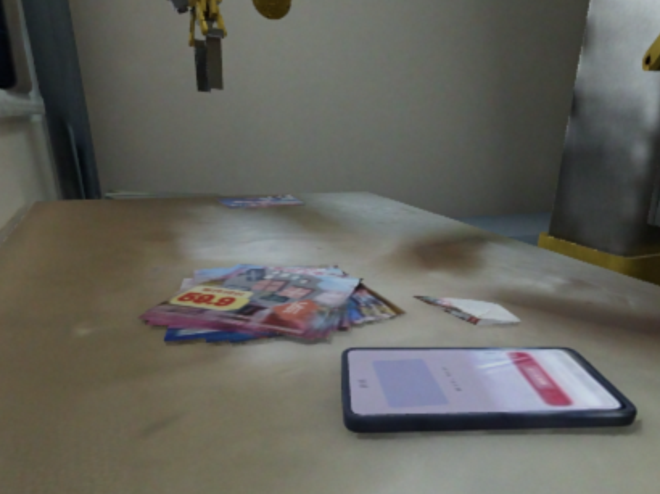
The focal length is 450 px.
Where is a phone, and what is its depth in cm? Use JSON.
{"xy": [483, 374], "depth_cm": 27.5}
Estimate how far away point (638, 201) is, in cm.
58.1
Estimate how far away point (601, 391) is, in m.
0.263
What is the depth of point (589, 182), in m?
0.631
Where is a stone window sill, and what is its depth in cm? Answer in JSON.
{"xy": [5, 98], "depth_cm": 58.4}
